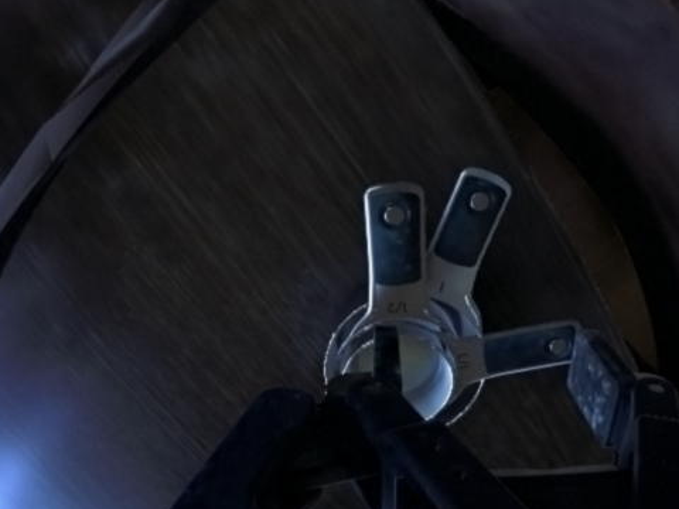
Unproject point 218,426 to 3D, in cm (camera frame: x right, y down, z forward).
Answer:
(-8.3, 11.2, 33.2)

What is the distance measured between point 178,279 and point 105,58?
26.7cm

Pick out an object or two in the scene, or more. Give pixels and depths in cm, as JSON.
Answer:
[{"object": "silver container", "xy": [446, 267], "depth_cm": 25.3}]

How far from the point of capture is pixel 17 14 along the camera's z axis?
264 mm

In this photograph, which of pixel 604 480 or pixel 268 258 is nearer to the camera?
pixel 604 480

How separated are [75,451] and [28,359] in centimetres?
7.7

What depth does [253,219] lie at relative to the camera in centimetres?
29.6

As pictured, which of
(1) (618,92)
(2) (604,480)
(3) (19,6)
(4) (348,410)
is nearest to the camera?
(2) (604,480)

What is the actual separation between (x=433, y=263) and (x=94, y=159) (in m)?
0.204

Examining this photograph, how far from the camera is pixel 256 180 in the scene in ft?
0.952

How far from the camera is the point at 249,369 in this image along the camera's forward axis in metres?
0.321

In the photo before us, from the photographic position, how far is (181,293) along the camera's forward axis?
30.8 centimetres

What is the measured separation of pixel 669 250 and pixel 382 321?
0.205m

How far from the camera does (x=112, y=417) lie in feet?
1.092

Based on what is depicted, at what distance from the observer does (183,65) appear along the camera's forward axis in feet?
0.899

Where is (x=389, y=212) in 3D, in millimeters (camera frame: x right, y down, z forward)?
(22, -19, 235)

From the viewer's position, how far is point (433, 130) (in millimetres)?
281

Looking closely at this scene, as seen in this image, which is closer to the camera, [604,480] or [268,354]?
[604,480]
